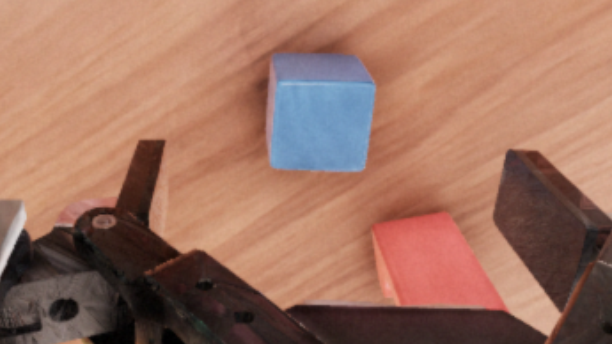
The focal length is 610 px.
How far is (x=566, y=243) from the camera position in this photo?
0.14 m

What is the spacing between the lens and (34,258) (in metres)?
0.11

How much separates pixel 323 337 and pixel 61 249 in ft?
0.17

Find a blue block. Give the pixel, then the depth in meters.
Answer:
[329,87], 0.182 meters

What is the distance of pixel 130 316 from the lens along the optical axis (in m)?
0.12

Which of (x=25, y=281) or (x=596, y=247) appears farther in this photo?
(x=596, y=247)

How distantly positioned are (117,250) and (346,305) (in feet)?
0.13

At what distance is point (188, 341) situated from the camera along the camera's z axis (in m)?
0.09

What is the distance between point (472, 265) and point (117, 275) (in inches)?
5.68

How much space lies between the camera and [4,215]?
0.10 metres

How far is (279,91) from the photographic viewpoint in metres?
0.18

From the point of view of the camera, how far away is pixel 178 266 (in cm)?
9.3

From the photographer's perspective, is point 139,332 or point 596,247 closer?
point 139,332

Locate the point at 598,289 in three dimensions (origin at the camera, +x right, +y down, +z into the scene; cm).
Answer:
(4.2, 1.7, 9.9)

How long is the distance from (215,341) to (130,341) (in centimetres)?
4.1

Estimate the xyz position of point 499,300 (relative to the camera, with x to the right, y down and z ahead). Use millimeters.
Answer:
(57, 38, 198)

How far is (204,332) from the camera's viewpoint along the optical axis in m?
0.08
